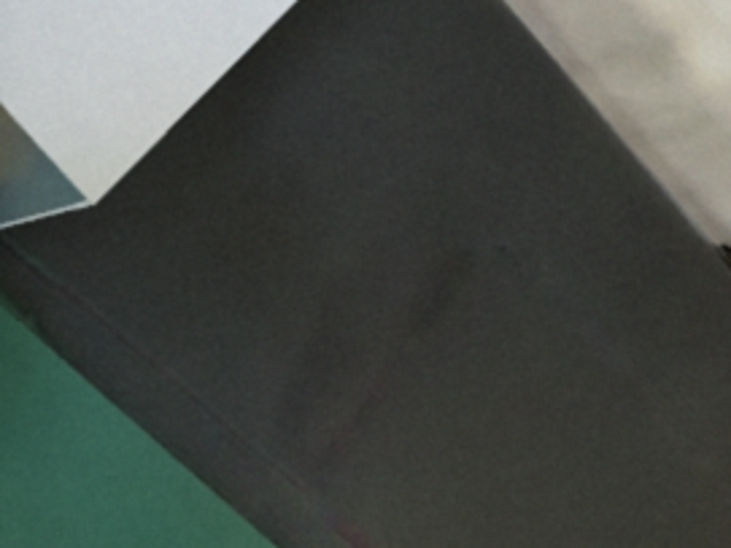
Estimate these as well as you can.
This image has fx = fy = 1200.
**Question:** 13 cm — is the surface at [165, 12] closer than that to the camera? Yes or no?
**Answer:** no

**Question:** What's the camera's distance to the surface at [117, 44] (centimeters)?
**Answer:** 23.0 cm

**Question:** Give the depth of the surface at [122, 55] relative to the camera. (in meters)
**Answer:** 0.230 m

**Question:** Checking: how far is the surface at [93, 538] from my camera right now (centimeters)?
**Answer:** 30.1 cm

